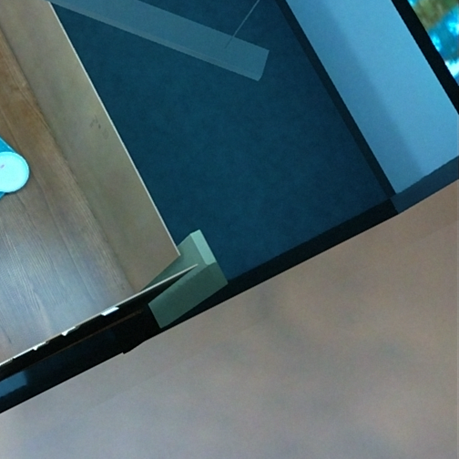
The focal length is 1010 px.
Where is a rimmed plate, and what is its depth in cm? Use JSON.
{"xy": [1, 168], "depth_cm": 430.4}
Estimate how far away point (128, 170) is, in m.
3.713
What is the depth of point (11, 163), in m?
4.318
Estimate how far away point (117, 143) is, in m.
3.711
